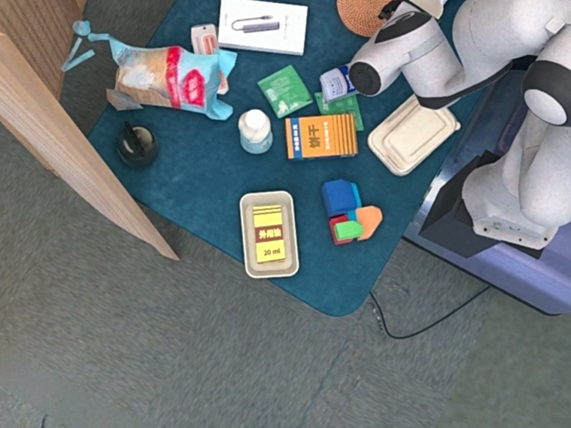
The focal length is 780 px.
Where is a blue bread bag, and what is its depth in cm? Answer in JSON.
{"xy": [144, 81], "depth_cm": 161.9}
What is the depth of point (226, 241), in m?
1.671
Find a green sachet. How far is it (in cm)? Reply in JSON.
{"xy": [281, 97], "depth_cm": 172.3}
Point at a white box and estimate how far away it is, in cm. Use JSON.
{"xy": [261, 19], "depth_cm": 174.0}
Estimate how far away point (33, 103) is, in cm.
95.1
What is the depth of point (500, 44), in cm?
111.9
